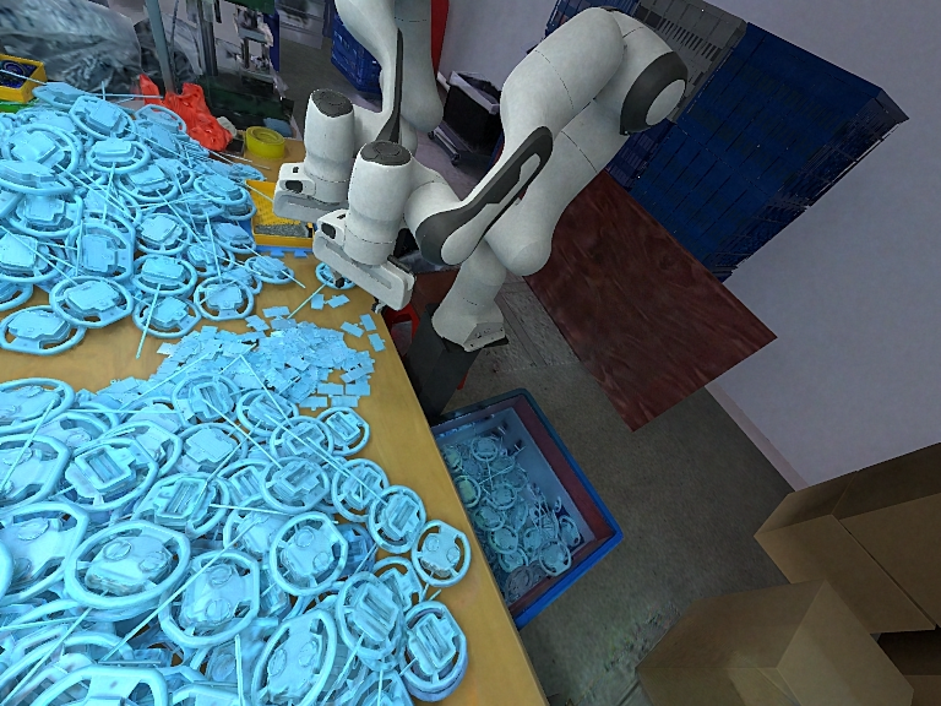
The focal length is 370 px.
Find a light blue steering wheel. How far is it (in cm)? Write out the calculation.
Location: (435, 559)
Edges: (412, 563), (470, 553)
Span in pixels = sqrt((470 - 412)**2 + (563 - 553)**2) = 59 px
Real span ~ 10.4 cm
Depth = focal length * real span / span in pixels = 370 * 10.4 / 59 = 65.2 cm
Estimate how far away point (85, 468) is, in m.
0.475
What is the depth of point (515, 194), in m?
0.566
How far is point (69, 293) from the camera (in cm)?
63.8
